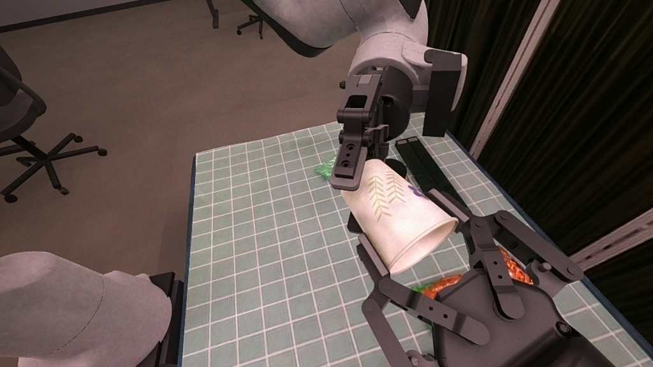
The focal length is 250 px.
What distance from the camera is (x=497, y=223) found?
0.191 m

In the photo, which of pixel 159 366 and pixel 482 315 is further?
pixel 159 366

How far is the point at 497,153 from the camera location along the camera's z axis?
101.7cm

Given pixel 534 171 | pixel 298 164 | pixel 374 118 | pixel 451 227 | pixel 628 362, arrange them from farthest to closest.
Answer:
pixel 534 171 > pixel 298 164 > pixel 628 362 > pixel 374 118 > pixel 451 227

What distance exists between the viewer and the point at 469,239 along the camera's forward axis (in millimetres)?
204

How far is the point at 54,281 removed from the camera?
29.7 centimetres

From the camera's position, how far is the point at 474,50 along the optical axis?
0.882m

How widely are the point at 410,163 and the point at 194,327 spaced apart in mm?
559

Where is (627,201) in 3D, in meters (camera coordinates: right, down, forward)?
(0.764, 0.046, 0.644)

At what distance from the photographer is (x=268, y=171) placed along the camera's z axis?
665mm

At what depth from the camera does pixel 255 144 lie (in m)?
0.734

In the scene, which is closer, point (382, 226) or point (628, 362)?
point (382, 226)

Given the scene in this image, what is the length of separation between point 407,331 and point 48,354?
1.614 ft

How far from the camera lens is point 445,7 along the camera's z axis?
86.2 centimetres

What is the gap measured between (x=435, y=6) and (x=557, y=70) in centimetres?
43.7

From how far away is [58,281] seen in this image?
0.301 m

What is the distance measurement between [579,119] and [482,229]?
0.803 m

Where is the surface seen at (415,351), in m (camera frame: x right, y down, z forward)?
(0.057, 0.108, 0.163)

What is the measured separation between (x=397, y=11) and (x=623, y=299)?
3.577ft

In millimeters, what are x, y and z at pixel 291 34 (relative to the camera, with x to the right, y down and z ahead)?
(-44, -189, 323)

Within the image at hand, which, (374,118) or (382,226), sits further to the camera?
(374,118)

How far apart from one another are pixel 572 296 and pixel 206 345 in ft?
2.044

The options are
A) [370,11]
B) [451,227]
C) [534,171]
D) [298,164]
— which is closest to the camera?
[451,227]
